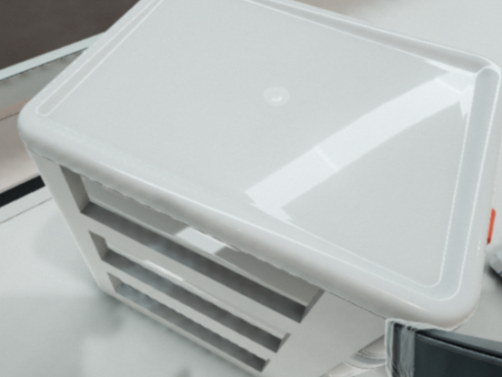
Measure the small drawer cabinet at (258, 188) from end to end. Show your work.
Physical span ≈ 16.1 cm
Opposite edges: (17, 119), (485, 254)
Span in pixels = √((485 - 17)² + (254 - 119)²) = 487 px
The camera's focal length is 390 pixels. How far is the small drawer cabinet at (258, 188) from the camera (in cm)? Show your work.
Distance = focal length × physical span / span in pixels = 390 × 16.1 / 487 = 12.9 cm
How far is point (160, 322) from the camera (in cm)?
26.0
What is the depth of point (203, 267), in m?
0.161
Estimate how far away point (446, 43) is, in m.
0.430
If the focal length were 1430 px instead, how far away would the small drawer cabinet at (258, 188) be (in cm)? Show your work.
Distance = focal length × physical span / span in pixels = 1430 × 16.1 / 487 = 47.3 cm
